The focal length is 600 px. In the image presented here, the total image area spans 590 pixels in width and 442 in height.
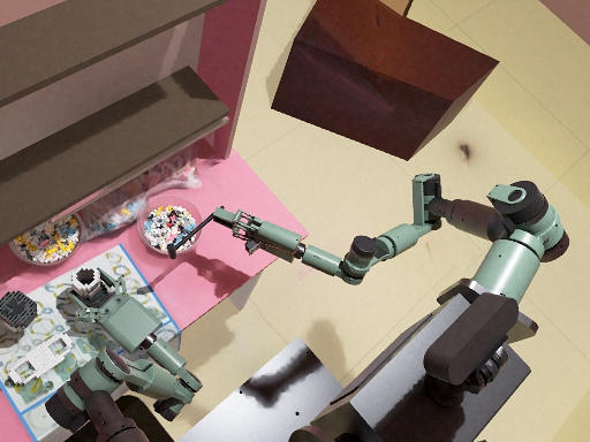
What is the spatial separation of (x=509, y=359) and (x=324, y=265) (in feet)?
1.610

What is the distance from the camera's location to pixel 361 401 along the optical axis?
34.27 inches

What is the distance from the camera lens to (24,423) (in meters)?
1.278

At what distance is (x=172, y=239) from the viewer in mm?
1512

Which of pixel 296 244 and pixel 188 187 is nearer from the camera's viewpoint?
pixel 296 244

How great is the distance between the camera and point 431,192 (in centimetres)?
148.5

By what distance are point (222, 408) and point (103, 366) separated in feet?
2.773

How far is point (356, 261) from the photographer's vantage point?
130.7cm

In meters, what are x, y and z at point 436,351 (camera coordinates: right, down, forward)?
(0.179, 0.166, 0.762)

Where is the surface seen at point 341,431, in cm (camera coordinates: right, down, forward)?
(7.4, 33.5, 95.6)

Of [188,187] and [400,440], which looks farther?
[188,187]

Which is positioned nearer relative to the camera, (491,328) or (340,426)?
(491,328)

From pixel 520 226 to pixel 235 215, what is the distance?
0.601 metres

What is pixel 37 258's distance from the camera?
4.540ft

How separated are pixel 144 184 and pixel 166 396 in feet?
1.856

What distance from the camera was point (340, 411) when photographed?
2.994ft

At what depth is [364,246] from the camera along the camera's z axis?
50.93 inches
